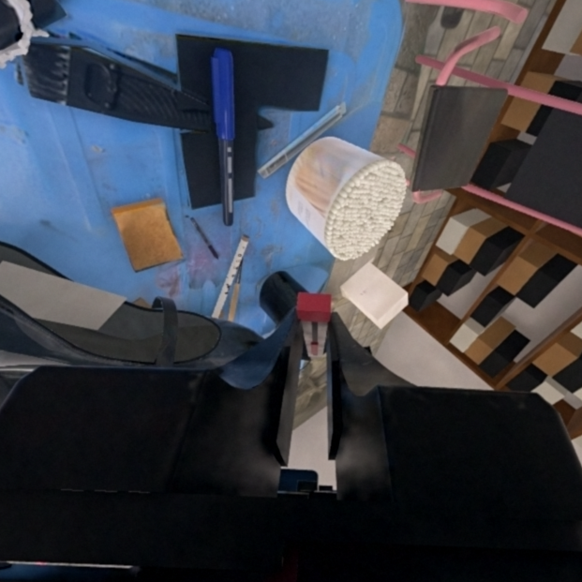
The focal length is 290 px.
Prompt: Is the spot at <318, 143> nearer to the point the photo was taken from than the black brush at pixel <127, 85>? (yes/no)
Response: No.

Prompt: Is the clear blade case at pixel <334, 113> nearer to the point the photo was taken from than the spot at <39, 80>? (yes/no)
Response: No.

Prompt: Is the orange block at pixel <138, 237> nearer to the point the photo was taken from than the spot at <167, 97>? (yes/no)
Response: No.

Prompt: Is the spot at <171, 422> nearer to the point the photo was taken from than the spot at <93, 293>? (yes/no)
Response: Yes.

